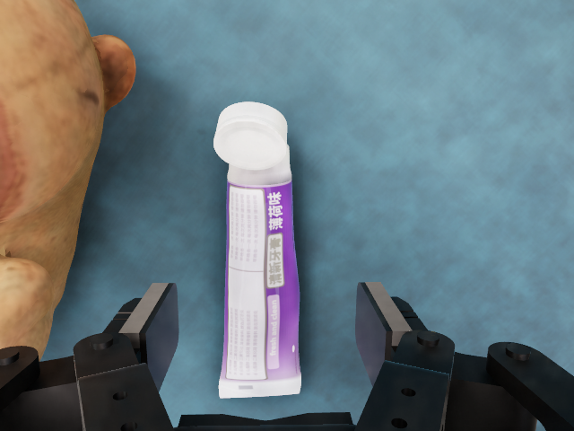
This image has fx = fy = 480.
* **camera-to-toothpaste tube at column 271, row 347 distance:** 26.2 cm
* **the surface at column 184, row 287 distance from lens:** 27.8 cm
* **the surface at column 150, row 263 camera range:** 27.4 cm
* **closest to lens, the surface at column 366, row 348 or the surface at column 192, row 120:** The surface at column 366, row 348
* **depth to the surface at column 75, row 334:** 28.2 cm
* **distance between the surface at column 366, row 348 and the toothpaste tube at column 271, row 347:** 13.0 cm
* **the surface at column 184, row 287 to the surface at column 75, row 334 straight line:** 7.1 cm
* **the surface at column 341, row 259 depth estimate:** 27.7 cm
